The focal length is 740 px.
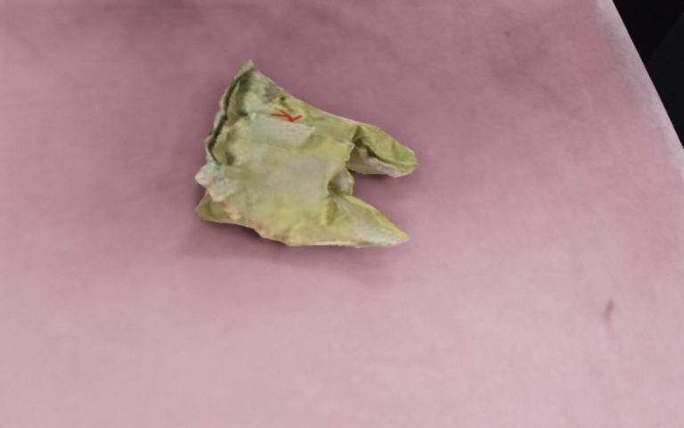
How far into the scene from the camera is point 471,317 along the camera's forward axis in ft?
1.133

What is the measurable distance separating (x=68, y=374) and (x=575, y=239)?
0.246 m

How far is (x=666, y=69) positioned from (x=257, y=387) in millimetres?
549

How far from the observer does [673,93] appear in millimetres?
730

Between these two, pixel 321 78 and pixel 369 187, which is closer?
pixel 369 187

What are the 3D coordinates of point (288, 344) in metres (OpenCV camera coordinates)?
(-0.024, 0.057, 0.327)

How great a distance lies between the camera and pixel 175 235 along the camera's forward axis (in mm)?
346

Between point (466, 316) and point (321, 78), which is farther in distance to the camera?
point (321, 78)

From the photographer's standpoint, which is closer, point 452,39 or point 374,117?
point 374,117

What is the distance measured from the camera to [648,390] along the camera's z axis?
1.112 feet

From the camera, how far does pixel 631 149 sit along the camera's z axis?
16.09 inches

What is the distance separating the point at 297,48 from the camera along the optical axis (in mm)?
413

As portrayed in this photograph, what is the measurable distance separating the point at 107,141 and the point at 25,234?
0.199 feet

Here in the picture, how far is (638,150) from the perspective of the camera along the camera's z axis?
1.342ft

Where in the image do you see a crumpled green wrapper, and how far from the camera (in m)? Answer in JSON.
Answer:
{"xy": [294, 163], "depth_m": 0.337}

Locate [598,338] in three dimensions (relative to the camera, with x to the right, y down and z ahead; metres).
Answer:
(0.120, 0.058, 0.349)

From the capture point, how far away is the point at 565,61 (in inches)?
17.13

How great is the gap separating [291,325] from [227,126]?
0.326 ft
